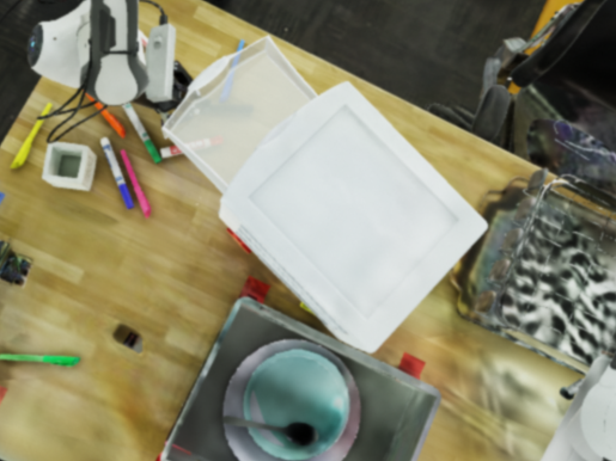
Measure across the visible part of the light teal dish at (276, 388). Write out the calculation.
Real span ~ 18.8 cm
Opposite edges: (296, 350), (296, 459)
Span in pixels = 459 - 350 = 109 px
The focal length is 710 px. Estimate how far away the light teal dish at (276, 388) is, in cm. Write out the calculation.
Distance = focal length * real span / span in pixels = 710 * 18.8 / 109 = 122.5 cm
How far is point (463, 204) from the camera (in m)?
1.105
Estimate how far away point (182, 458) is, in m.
1.205
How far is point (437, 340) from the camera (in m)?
1.367
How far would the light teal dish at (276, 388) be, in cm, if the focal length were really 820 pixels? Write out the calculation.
Distance = focal length * real span / span in pixels = 820 * 18.8 / 109 = 141.4 cm
